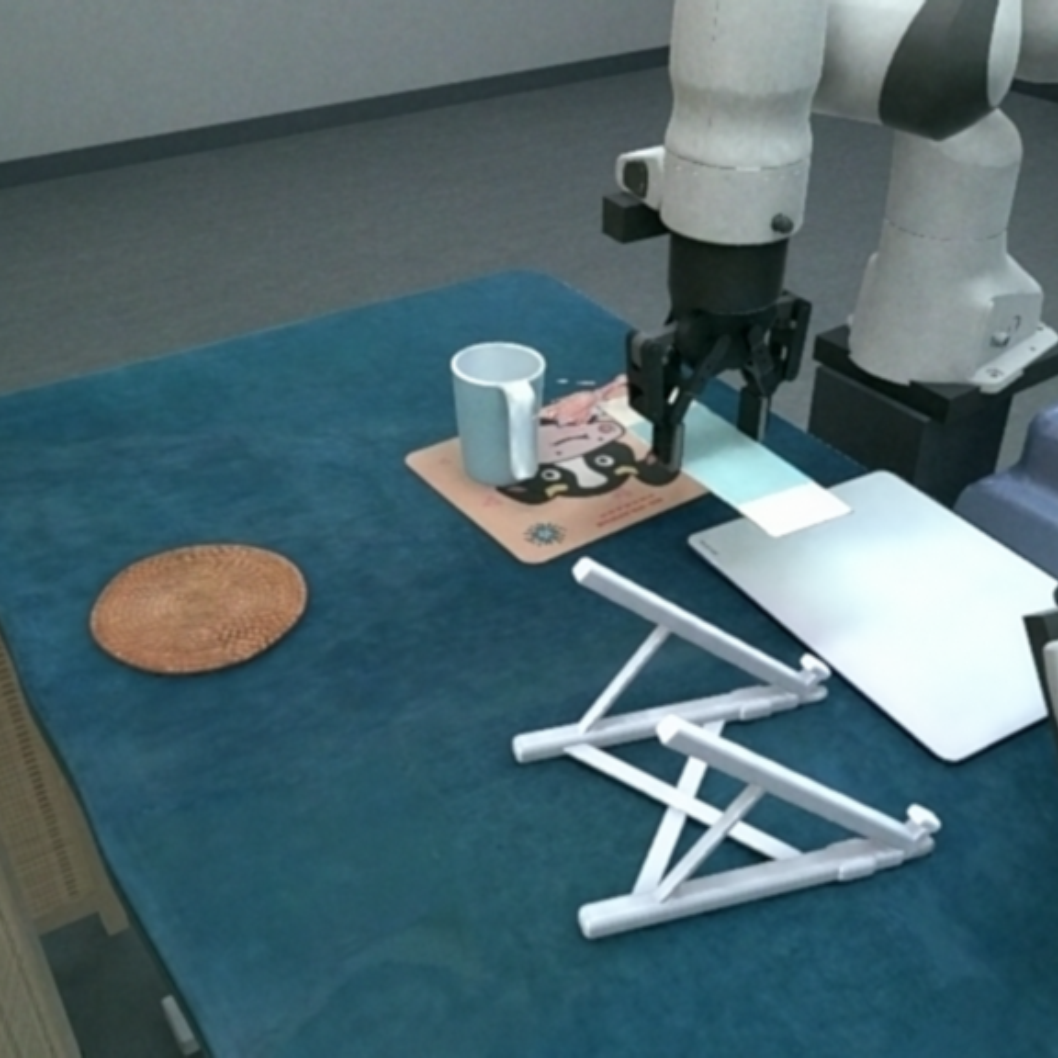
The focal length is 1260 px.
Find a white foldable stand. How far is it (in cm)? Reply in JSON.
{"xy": [651, 904], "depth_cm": 69.3}
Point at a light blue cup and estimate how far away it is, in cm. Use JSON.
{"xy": [485, 430], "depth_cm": 103.5}
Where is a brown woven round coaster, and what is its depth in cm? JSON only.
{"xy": [188, 607], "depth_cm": 92.4}
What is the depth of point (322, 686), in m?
0.86
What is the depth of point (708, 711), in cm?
82.5
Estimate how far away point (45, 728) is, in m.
0.83
